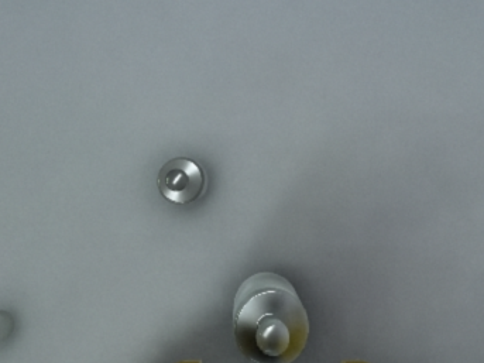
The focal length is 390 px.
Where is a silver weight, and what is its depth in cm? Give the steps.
Position in the image: (273, 324)
Edge pixels: (232, 319), (307, 319)
Size in the image = 307 - 232 = 75 px
Real size ~ 1.9 cm
Depth = focal length * real size / size in the image = 390 * 1.9 / 75 = 9.9 cm
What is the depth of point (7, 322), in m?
0.114
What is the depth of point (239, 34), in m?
0.131
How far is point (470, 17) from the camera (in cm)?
13.2
